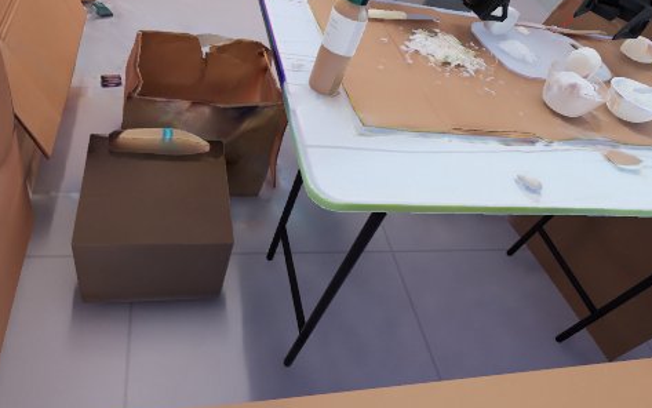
Q1. Distance between the bottle at pixel (348, 21) and the spot at (259, 105) please
A1. 2.1 feet

Q2. Tell me which of the spot at (259, 105) and the bottle at pixel (348, 21) is more distant from the lens.
A2. The spot at (259, 105)

Q3. Roughly how far is the spot at (244, 146) from the spot at (251, 98) in the actual scene?
A3. 1.0 feet

